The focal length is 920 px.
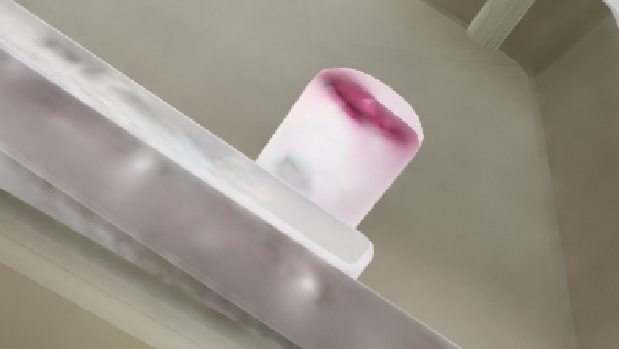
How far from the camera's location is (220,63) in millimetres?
291

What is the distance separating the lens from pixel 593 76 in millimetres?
396

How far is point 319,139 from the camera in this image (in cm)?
18.2

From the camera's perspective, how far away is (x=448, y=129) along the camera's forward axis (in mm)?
346

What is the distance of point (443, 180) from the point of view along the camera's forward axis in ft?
1.024

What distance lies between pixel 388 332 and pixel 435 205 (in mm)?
134

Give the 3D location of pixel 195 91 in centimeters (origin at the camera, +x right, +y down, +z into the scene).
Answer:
(-3.3, -2.4, 26.9)

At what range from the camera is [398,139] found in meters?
0.182

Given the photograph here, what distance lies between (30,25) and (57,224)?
0.064m

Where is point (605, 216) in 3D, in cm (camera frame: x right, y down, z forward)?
(9.7, 1.4, 31.2)

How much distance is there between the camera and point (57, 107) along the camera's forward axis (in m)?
0.163

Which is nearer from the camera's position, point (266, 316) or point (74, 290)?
point (74, 290)

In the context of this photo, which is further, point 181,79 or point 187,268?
point 181,79

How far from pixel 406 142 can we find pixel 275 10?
0.571 feet

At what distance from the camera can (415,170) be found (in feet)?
1.005

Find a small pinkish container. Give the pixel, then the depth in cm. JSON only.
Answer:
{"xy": [338, 168], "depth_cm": 18.3}

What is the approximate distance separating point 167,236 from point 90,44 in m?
0.122

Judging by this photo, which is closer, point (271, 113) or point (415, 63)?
point (271, 113)
